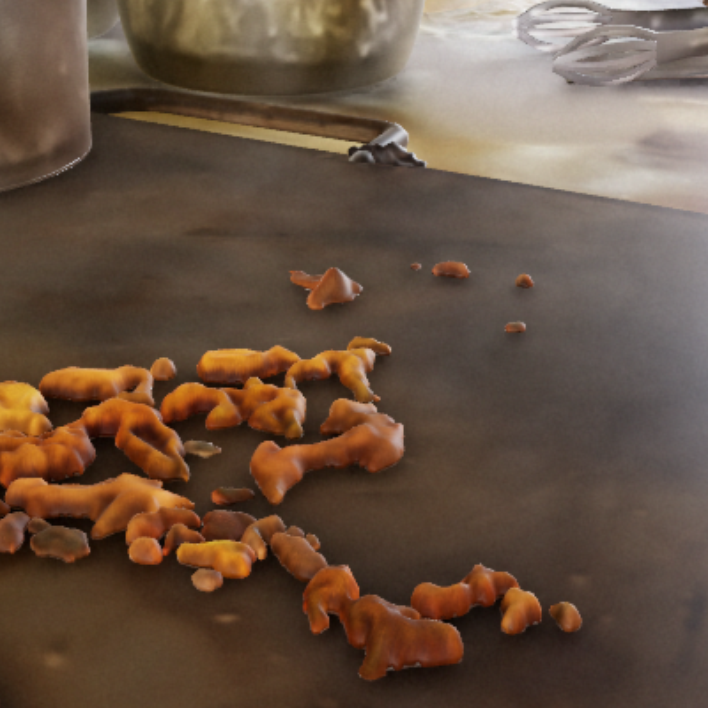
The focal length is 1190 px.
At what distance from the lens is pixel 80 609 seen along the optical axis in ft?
0.778

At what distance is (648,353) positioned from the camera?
345 millimetres

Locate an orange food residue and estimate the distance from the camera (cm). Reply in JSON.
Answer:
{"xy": [165, 452], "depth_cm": 28.5}

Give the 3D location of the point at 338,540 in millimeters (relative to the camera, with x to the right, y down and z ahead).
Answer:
(-3, 41, 259)

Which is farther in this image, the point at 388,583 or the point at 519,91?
the point at 519,91

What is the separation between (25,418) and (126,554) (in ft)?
0.199

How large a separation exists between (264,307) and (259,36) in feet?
1.114

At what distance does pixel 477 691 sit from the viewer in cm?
21.7

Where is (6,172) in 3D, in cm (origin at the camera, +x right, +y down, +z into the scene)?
(-13.6, -7.1, 46.5)

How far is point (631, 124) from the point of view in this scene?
65.3 cm

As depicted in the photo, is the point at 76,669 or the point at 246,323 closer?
the point at 76,669

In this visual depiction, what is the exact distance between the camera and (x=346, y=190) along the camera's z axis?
47.5cm

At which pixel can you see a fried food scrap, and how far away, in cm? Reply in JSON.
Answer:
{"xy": [29, 409], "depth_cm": 29.9}

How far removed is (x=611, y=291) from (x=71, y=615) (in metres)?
0.218

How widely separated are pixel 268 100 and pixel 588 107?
186mm

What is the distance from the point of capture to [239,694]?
0.708ft

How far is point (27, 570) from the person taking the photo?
0.248 metres

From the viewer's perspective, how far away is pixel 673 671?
0.731 feet

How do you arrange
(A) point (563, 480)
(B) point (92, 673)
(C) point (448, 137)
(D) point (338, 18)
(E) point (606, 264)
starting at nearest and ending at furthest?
(B) point (92, 673)
(A) point (563, 480)
(E) point (606, 264)
(C) point (448, 137)
(D) point (338, 18)
